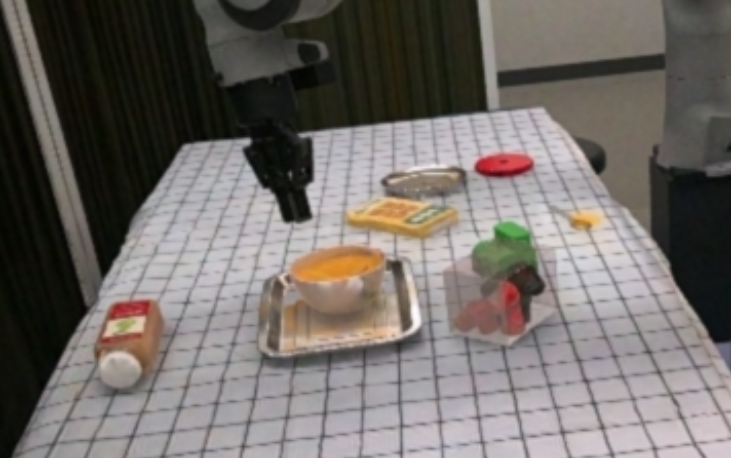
From this vantage point, how far off is the silver metal tray seen at (311, 323)? Answer: From where the picture was taken, the silver metal tray seen at (311, 323) is about 1.30 metres away.
What's the z-distance of the clear box seen at (504, 274) from the camera? Answer: From the viewpoint of this photo, the clear box seen at (504, 274) is 1.16 metres away.
What's the as-the-crow-flies distance from the silver metal tray seen at (311, 323) to the brown bottle seen at (126, 327)? Answer: The distance from the silver metal tray seen at (311, 323) to the brown bottle seen at (126, 327) is 0.21 metres.
What's the depth to the silver metal plate seen at (413, 181)? Answer: The camera is separated from the silver metal plate seen at (413, 181) by 1.77 metres.
does the brown bottle seen at (126, 327) sit closer to the lens than the spot at pixel (411, 257) does Answer: yes
Say the depth of the spot at pixel (411, 155). Answer: From the lens, the spot at pixel (411, 155) is about 1.93 metres away.
